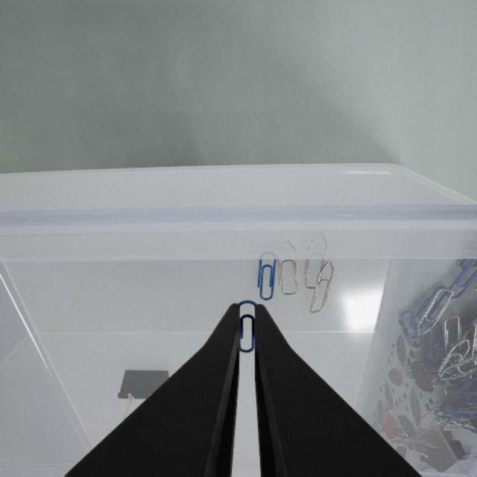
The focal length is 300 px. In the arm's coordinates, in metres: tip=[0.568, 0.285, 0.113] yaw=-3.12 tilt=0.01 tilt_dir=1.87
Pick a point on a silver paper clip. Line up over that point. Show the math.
Silver paper clip: pixel (296, 275)
Spot straight below the gripper: (247, 268)
Error right in the image ~ 0.022 m
Error up in the image ~ -0.002 m
Image right, in the arm's axes = (cos(yaw), sin(yaw)) = (cos(-3.12), sin(-3.12)) = (-1.000, -0.022)
Image up, in the arm's axes = (-sin(yaw), cos(yaw)) = (0.022, -1.000)
Move = error right * image right + error up * image up = 0.022 * (-1.000, -0.022) + (-0.002) * (0.022, -1.000) = (-0.022, 0.002) m
Target = tip + move = (0.568, 0.285) + (-0.022, 0.002) = (0.546, 0.287) m
Distance to move = sqrt((-0.022)**2 + 0.002**2) = 0.022 m
Lined up before the move (within 0.02 m)? 0.022 >= 0.02, so no
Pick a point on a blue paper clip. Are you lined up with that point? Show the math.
Blue paper clip: pixel (273, 275)
Spot straight below the gripper: (247, 268)
Error right in the image ~ 0.012 m
Error up in the image ~ -0.002 m
Image right, in the arm's axes = (cos(yaw), sin(yaw)) = (cos(-3.12), sin(-3.12)) = (-1.000, -0.022)
Image up, in the arm's axes = (-sin(yaw), cos(yaw)) = (0.022, -1.000)
Move = error right * image right + error up * image up = 0.012 * (-1.000, -0.022) + (-0.002) * (0.022, -1.000) = (-0.012, 0.002) m
Target = tip + move = (0.568, 0.285) + (-0.012, 0.002) = (0.556, 0.287) m
Distance to move = sqrt((-0.012)**2 + 0.002**2) = 0.012 m
Lined up (within 0.02 m)? 0.012 < 0.02, so yes
